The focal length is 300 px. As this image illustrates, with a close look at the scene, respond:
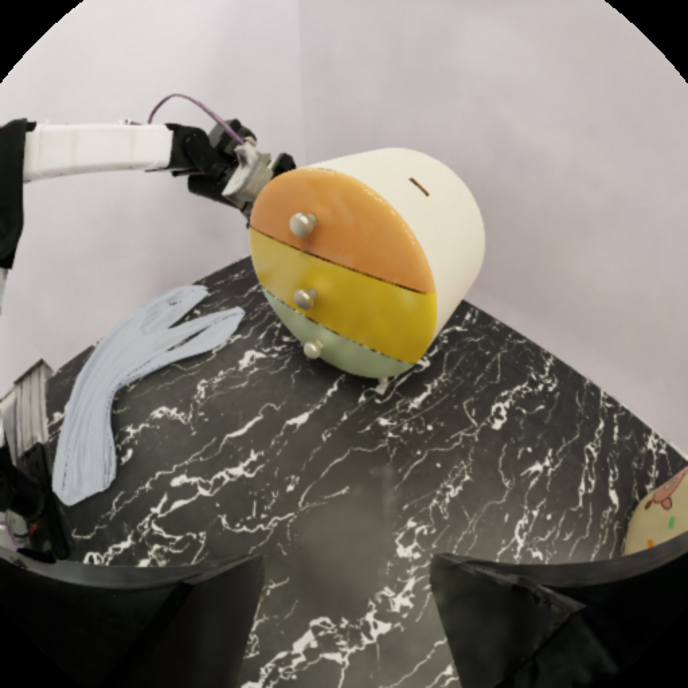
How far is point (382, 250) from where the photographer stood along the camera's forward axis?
8.52 inches

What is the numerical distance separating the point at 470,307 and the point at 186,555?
54.8 centimetres

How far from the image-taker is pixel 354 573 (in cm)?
22.4

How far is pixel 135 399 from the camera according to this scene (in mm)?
348

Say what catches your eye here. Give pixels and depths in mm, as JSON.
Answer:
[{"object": "multicolored cylinder", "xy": [379, 304], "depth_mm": 249}, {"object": "pale blue strip", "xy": [93, 436], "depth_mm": 277}]

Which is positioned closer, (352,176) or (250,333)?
(352,176)

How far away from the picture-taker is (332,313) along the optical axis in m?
0.291

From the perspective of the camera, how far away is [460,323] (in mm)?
459

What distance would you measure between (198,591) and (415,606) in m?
0.275

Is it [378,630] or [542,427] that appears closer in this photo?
[378,630]

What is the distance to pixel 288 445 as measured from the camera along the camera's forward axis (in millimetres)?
318

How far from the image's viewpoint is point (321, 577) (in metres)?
0.220

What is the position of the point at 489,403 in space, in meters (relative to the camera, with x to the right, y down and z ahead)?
(0.192, 0.079, 0.354)

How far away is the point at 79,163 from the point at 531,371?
62.9 centimetres

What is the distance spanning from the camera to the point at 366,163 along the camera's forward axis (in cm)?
23.2

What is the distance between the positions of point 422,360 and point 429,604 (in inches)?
12.04

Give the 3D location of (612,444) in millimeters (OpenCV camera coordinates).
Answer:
(394, 147, 293)

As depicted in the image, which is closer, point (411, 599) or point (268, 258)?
point (411, 599)
